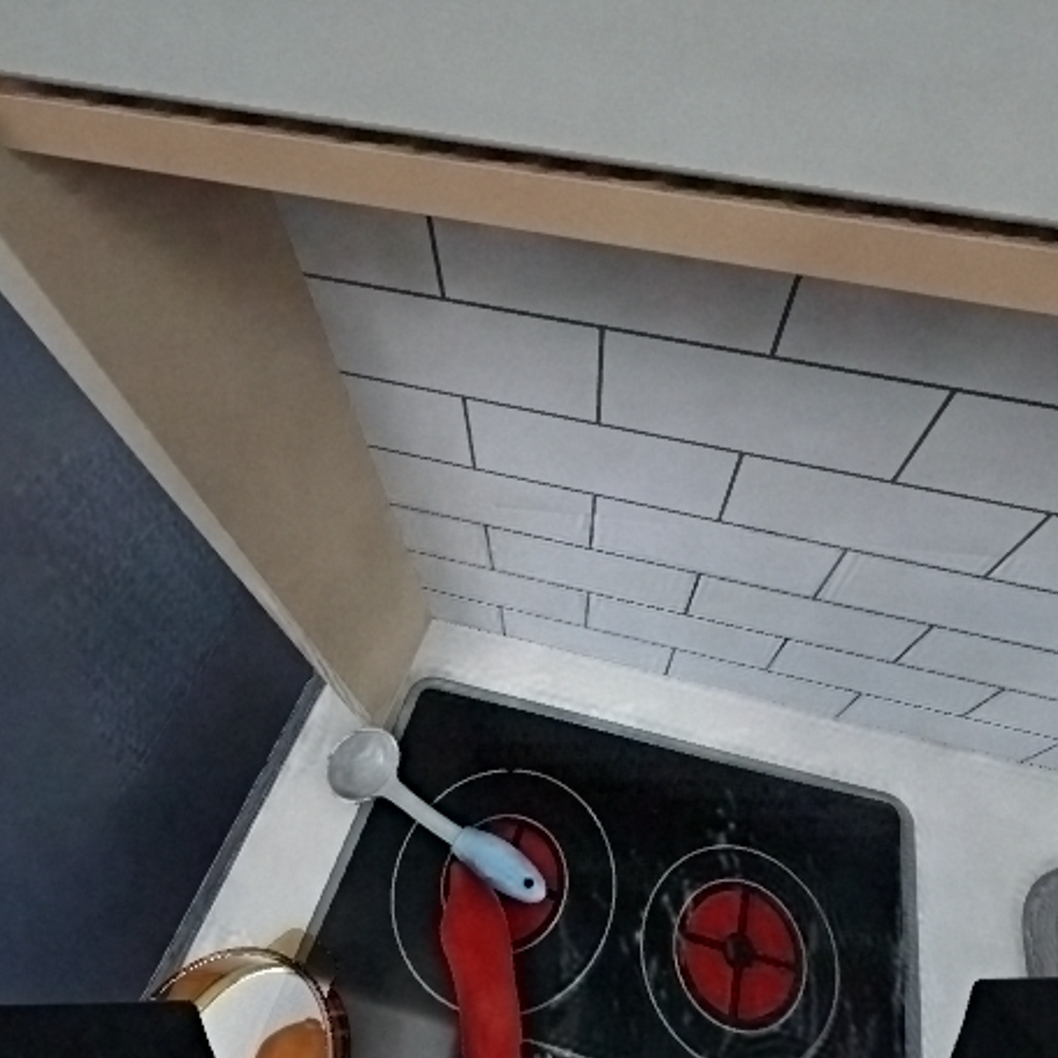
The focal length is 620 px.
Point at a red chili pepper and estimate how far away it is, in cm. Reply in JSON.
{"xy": [483, 964], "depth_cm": 26.0}
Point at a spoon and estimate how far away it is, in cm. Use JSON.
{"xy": [377, 762], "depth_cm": 32.8}
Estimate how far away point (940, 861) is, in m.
0.31
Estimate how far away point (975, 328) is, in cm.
15.6
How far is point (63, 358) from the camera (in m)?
0.14
